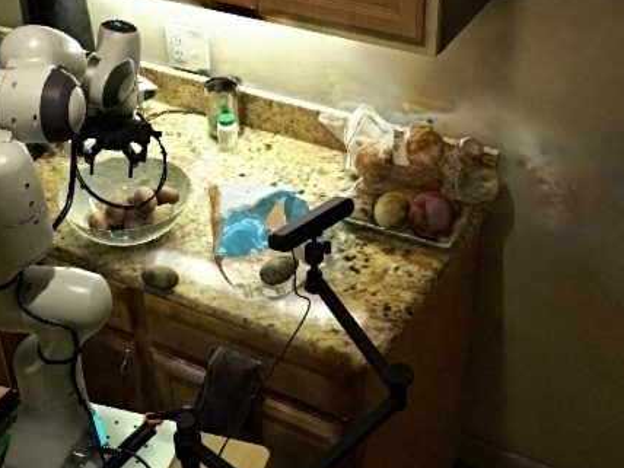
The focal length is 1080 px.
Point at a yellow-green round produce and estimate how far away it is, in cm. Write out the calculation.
Location: (392, 203)
Edge pixels: (392, 192), (392, 229)
Span in the image = 229 − 192 = 37 px
Physical span ≈ 8.0 cm
Depth = focal length × physical span / span in the image = 1080 × 8.0 / 37 = 233.5 cm
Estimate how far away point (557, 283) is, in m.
2.50
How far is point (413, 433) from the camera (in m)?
2.52
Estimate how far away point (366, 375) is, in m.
2.11
